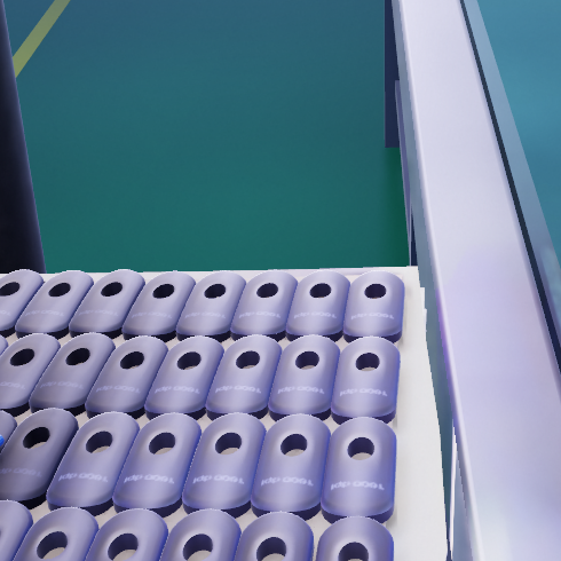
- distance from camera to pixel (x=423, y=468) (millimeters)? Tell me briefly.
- The camera sees pixel (x=423, y=468) at a depth of 420 mm.
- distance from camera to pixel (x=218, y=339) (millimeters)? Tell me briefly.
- The camera sees pixel (x=218, y=339) at a depth of 500 mm.
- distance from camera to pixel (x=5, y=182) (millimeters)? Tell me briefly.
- The camera sees pixel (x=5, y=182) at a depth of 660 mm.
